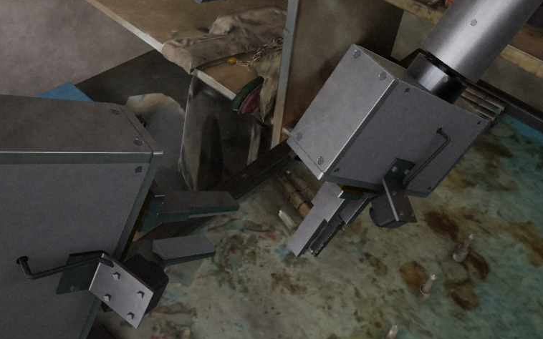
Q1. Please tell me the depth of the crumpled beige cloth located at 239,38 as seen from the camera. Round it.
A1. Around 141 cm.

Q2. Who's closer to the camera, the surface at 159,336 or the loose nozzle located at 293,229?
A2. That would be the loose nozzle located at 293,229.

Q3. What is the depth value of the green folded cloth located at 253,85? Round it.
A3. Looks like 130 cm.

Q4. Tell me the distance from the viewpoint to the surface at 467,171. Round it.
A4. 76 cm, roughly.

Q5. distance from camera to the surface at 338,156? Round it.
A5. The surface at 338,156 sits about 35 cm away.

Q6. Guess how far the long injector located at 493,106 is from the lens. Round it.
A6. 84 cm.

